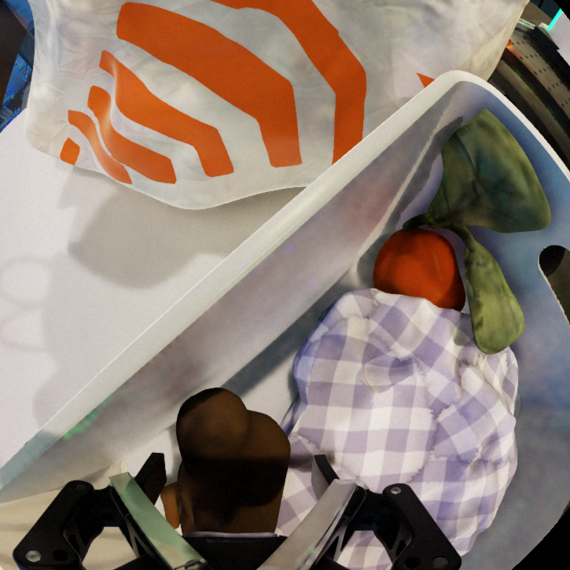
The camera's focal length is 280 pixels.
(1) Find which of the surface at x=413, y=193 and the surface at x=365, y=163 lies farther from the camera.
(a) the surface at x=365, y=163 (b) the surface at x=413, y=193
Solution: b
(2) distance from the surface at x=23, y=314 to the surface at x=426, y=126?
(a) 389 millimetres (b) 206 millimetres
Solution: a
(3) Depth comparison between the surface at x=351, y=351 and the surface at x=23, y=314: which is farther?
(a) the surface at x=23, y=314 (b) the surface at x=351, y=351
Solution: a
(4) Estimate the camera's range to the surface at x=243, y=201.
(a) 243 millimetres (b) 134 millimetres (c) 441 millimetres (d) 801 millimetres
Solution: a
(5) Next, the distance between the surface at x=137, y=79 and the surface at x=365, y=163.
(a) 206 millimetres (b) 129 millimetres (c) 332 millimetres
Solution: b
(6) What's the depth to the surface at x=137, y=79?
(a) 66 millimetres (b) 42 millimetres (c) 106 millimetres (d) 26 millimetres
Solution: c
